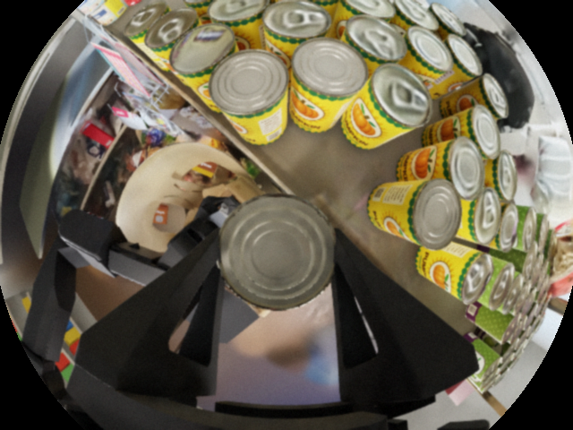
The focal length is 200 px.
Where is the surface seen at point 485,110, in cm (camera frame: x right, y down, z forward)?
(19.9, -10.4, 11.2)

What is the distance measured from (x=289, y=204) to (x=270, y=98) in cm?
7.6

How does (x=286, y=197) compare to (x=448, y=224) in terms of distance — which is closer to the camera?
(x=286, y=197)

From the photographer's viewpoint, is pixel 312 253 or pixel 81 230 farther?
pixel 81 230

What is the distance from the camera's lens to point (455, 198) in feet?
0.40

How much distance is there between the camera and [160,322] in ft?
0.13

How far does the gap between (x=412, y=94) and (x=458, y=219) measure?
10.4 cm

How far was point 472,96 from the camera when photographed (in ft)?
0.43

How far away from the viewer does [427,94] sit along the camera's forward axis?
4.43 inches

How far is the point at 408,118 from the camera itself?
115 millimetres

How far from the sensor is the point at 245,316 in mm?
1056

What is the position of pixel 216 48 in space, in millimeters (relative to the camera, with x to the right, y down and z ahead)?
(-52, -123, 109)

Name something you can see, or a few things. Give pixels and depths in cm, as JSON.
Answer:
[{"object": "can", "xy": [294, 240], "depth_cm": 8.8}]

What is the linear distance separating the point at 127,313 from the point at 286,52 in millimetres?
186

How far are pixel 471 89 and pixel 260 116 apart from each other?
0.24m

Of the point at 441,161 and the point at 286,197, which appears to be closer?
the point at 286,197

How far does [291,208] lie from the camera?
85 millimetres

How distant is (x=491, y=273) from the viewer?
12.8 centimetres
